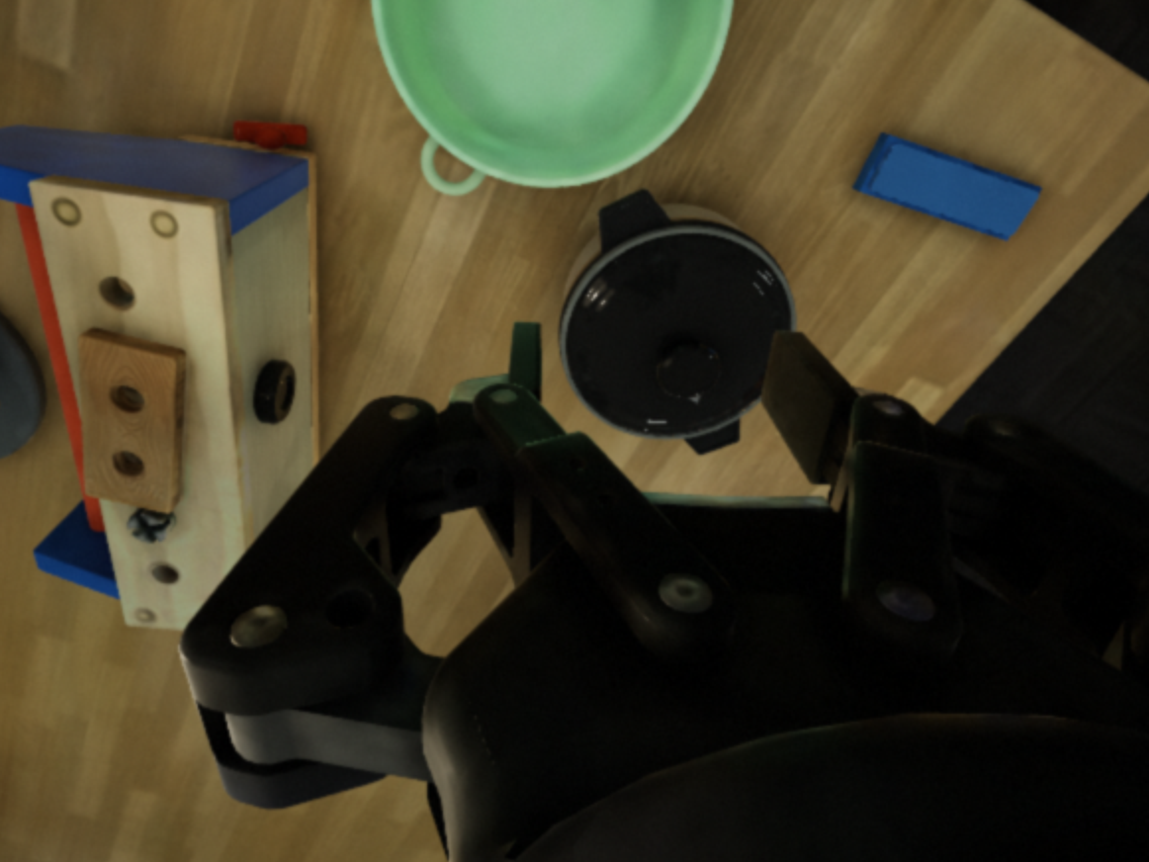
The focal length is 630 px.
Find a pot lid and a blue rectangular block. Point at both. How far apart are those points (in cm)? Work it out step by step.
Pot lid: at (673, 311), depth ≈ 31.4 cm
Blue rectangular block: at (973, 200), depth ≈ 34.5 cm
Gap in the image plane ≈ 18.3 cm
Depth gap = 34.5 - 31.4 = 3.1 cm
Straight-line distance = √(gap in the image plane² + depth gap²) = √(18.3² + 3.1²) = 18.6 cm
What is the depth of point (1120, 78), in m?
0.330
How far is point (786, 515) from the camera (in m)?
0.097
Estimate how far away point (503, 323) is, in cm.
39.7
